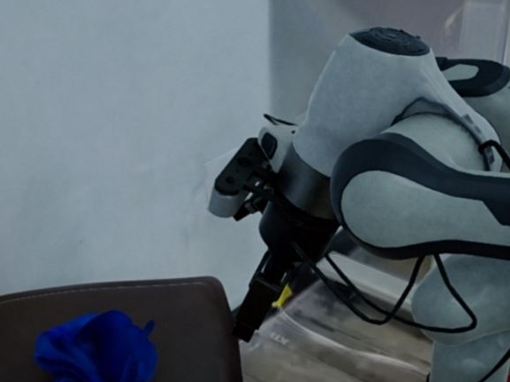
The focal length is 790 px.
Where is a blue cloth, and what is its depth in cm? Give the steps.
Position in the image: (83, 354)
Edges: (33, 359), (156, 352)
Apparent size = √((156 - 33)² + (359 - 352)²) = 123 px
Physical size ≈ 12.7 cm
Distance from the camera = focal length · physical size / apparent size = 790 · 12.7 / 123 = 81.6 cm
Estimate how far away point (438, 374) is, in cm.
118.2
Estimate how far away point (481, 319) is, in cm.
102.7
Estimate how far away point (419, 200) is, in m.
0.590
